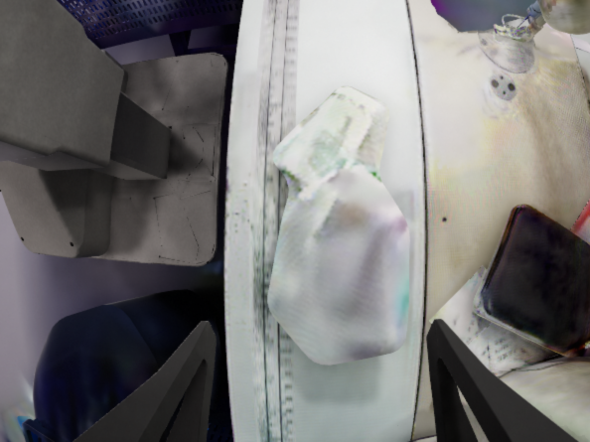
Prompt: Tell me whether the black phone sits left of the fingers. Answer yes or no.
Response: No

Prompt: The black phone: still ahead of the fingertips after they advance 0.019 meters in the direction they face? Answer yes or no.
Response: Yes

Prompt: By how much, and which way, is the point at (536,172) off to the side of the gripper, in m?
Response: 0.162 right

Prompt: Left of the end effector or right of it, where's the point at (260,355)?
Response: left

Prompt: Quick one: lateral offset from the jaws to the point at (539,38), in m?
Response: 0.197 right

